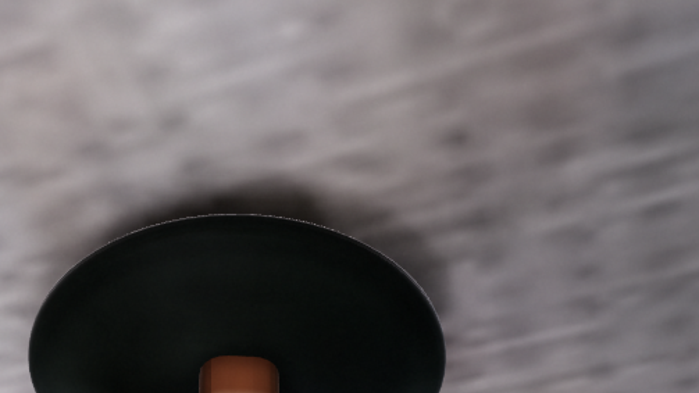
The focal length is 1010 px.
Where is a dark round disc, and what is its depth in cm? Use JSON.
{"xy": [246, 379], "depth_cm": 13.4}
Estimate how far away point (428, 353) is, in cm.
14.2
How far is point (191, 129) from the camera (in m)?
0.14
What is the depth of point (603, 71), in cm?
12.8
